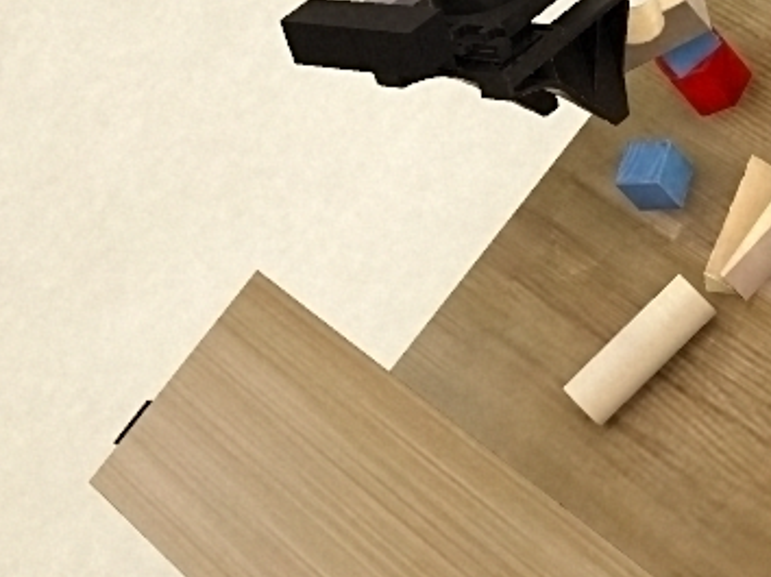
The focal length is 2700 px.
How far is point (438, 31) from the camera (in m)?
1.301
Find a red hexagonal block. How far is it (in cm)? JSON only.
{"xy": [721, 72], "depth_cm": 153.6}
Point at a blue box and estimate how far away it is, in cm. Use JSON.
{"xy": [656, 188], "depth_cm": 151.9}
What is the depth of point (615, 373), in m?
1.463
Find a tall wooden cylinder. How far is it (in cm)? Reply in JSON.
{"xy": [613, 386], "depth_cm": 146.3}
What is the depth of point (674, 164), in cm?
152.7
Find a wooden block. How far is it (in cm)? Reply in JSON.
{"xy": [650, 20], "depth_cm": 150.5}
